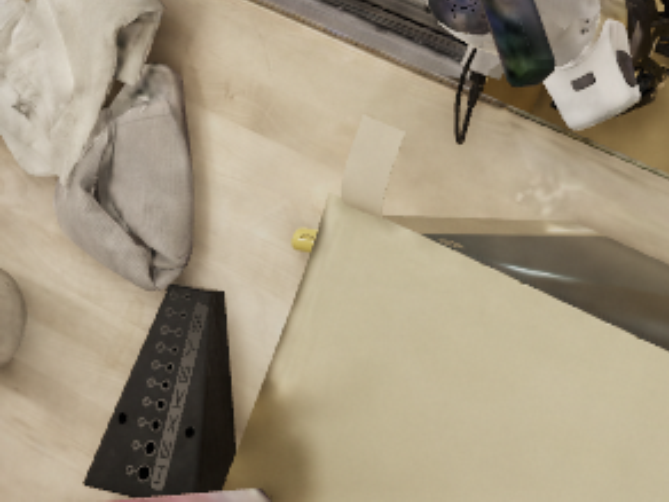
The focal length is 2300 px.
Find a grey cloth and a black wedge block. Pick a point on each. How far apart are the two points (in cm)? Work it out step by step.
Grey cloth: at (140, 140), depth: about 208.6 cm
Black wedge block: at (191, 383), depth: about 204.7 cm
Difference in the image plane: about 22.3 cm
Depth difference = 208.6 - 204.7 = 3.9 cm
Straight-line distance = sqrt(difference in the image plane^2 + depth difference^2) = sqrt(22.3^2 + 3.9^2) = 22.6 cm
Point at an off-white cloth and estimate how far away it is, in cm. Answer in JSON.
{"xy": [51, 102], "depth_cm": 215.9}
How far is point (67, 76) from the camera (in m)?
2.154
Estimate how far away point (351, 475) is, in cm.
160.5
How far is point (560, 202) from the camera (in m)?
1.917
